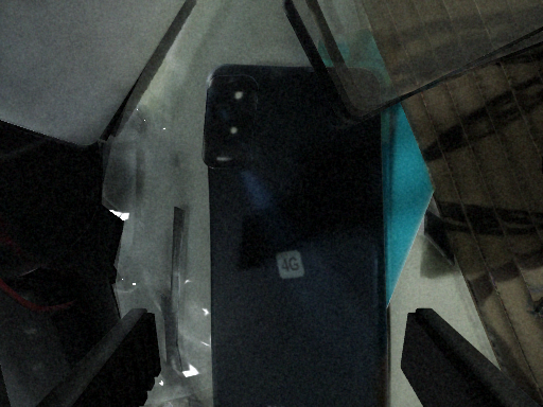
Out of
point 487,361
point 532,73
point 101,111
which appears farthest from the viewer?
point 101,111

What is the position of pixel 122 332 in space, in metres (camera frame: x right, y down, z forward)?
(-0.038, 0.033, 0.062)

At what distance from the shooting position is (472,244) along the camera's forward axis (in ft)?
0.33

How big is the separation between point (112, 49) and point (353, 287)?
0.16 metres

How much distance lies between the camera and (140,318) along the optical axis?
68mm

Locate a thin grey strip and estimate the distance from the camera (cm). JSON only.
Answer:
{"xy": [168, 313], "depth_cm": 13.3}

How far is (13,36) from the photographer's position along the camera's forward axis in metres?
0.09

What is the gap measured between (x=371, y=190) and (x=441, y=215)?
33mm

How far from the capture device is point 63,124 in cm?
12.1

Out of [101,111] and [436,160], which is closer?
[436,160]

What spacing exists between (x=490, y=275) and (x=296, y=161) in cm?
9.3

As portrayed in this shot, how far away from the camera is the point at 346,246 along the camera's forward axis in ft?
0.34

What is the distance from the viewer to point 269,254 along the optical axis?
109mm

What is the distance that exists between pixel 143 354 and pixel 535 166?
15.2cm

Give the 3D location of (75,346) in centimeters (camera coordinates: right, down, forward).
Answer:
(-11.1, 8.1, 13.9)

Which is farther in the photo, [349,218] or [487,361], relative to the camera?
[349,218]

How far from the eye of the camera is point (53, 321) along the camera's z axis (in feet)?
0.45

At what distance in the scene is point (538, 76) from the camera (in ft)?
0.32
